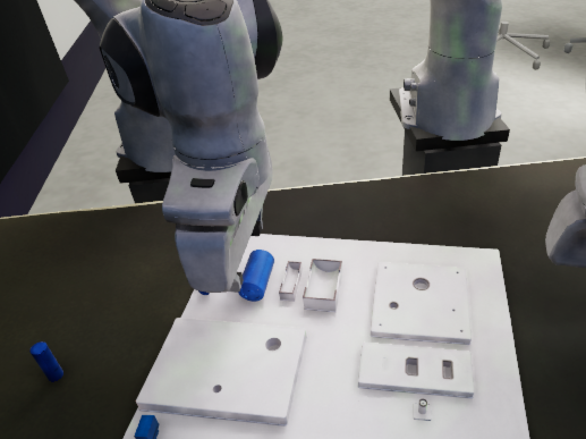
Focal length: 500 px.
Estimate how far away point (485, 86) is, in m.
0.839
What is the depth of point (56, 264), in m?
0.674
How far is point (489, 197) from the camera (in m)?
0.770
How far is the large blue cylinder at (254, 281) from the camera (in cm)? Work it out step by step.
Real size ≈ 6.4 cm
Edges: (248, 300), (264, 250)
Size in pixels = √((264 − 248)² + (300 − 250)²) = 52 px
Depth = focal length × real size / size in pixels = 500 × 6.4 / 52 = 61.5 cm
